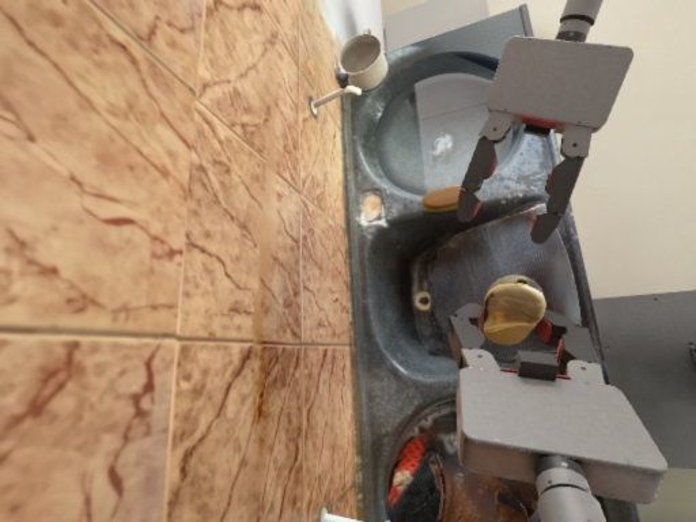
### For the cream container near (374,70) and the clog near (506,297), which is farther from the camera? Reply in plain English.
I think the cream container.

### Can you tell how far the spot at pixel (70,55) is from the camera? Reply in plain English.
Looks like 33.3 cm.

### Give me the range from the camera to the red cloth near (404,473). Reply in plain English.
It's about 93.9 cm away.

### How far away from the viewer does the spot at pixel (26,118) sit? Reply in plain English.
Around 29.2 cm.

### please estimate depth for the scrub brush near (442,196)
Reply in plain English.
The camera is 98.4 cm from the scrub brush near (442,196).

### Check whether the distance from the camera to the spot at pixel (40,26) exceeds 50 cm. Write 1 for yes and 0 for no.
0

